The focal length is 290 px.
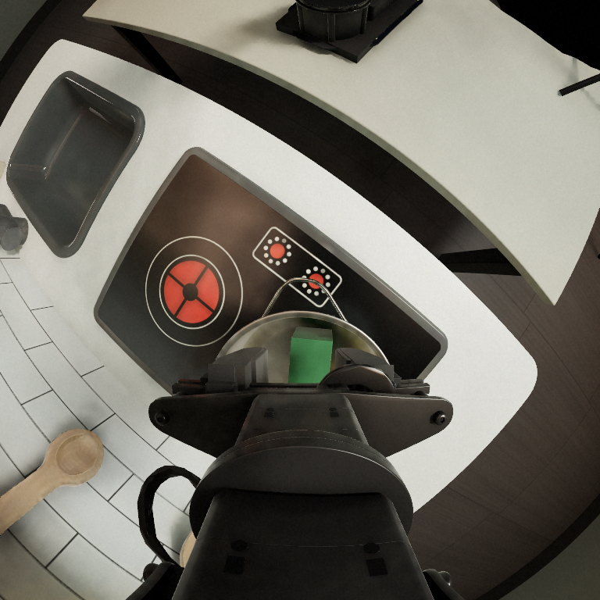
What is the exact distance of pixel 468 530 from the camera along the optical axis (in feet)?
2.702

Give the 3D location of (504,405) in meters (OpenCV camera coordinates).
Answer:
(0.191, 0.098, 0.217)

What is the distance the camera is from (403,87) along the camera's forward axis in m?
0.299

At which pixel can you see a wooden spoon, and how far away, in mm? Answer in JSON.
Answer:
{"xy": [61, 469], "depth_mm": 117}

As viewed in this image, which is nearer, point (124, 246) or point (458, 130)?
point (124, 246)

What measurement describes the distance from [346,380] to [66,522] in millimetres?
195

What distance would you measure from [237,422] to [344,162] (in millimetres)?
780

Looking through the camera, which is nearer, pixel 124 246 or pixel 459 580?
pixel 124 246

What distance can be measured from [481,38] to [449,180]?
29.2 centimetres

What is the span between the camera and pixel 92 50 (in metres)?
0.213

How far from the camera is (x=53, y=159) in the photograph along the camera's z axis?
295 millimetres

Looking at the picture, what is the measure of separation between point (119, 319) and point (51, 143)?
0.320m

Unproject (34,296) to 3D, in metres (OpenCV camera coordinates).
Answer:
(-0.295, -0.004, 0.234)

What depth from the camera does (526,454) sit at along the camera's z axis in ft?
2.522

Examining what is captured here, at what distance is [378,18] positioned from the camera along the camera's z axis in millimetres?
271

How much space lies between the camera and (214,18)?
0.999 feet

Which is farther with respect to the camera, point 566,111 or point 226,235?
point 566,111

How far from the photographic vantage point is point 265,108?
0.732 metres
